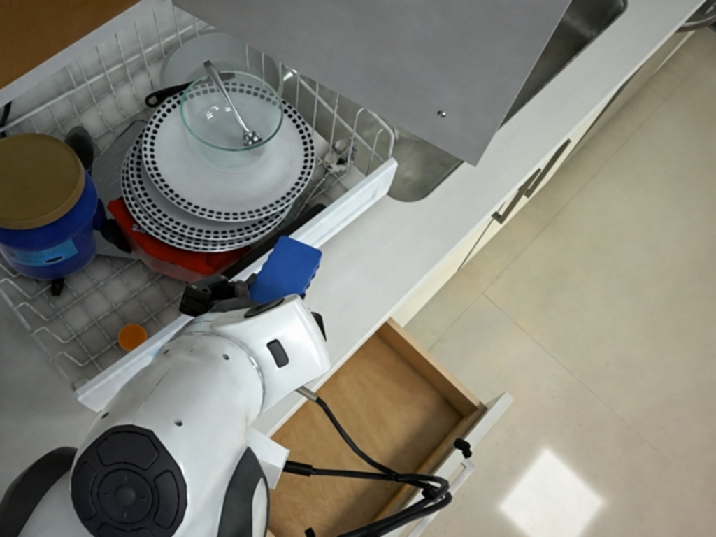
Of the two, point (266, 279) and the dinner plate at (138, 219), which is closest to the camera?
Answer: point (266, 279)
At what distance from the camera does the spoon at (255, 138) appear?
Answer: around 1.04 m
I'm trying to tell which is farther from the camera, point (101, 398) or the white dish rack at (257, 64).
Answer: the white dish rack at (257, 64)
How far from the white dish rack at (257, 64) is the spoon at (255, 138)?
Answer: around 0.22 m
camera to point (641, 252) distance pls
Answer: around 2.16 m
